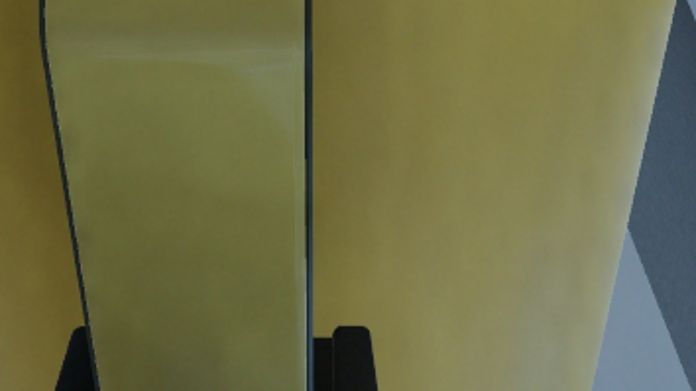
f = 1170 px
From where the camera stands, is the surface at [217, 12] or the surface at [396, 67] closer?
The surface at [217, 12].
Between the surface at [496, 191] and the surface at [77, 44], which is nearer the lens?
The surface at [77, 44].
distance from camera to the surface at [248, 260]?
9.6 cm.
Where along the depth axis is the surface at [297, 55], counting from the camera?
8.5 cm.
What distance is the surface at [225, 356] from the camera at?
10.3 cm.
